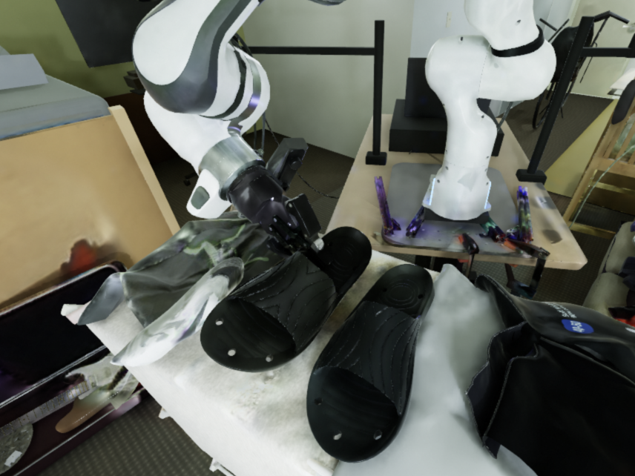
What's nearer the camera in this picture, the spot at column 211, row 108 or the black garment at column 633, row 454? The black garment at column 633, row 454.
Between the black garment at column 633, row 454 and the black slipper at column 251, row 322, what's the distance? Roughly 42.1 centimetres.
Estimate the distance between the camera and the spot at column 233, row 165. Roughly 47.6 centimetres.
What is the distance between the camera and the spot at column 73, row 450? Roughly 135.0 centimetres.
